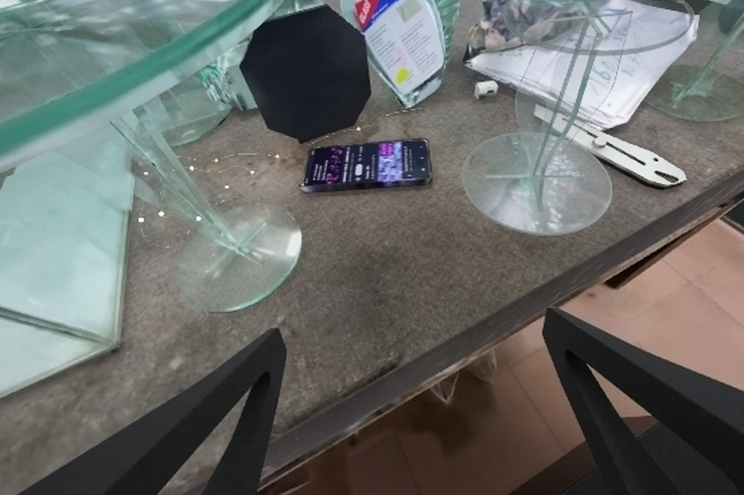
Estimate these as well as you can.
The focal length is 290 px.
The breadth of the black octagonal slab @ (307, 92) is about 14 cm.
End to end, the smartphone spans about 15 cm.
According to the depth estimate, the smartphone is 35 cm from the camera.
